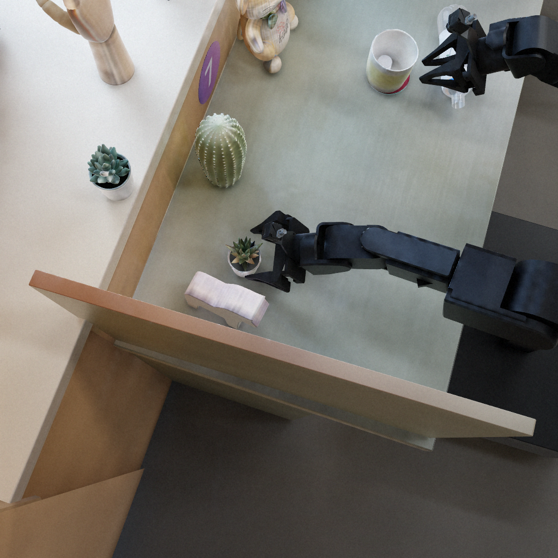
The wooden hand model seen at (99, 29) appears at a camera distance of 33.2 inches.
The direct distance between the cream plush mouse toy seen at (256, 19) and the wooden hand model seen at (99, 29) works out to 14.4 inches.
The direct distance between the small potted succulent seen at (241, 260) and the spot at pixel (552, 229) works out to 42.6 inches.
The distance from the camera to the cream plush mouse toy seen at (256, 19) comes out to 43.7 inches.
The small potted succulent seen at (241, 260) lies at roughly 40.8 inches from the camera.
